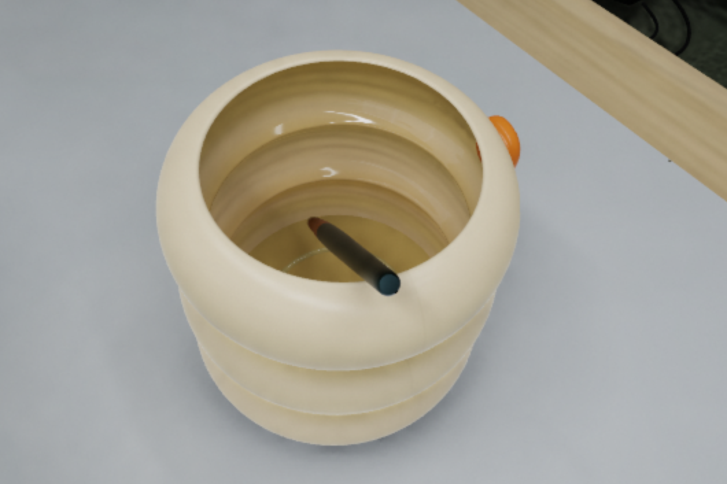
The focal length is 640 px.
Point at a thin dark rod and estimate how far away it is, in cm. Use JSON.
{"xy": [342, 250], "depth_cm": 17.0}
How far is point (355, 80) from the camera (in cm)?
21.9
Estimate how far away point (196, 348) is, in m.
0.237
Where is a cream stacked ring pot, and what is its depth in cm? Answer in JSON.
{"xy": [313, 316], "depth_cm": 14.8}
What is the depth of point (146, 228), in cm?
26.7
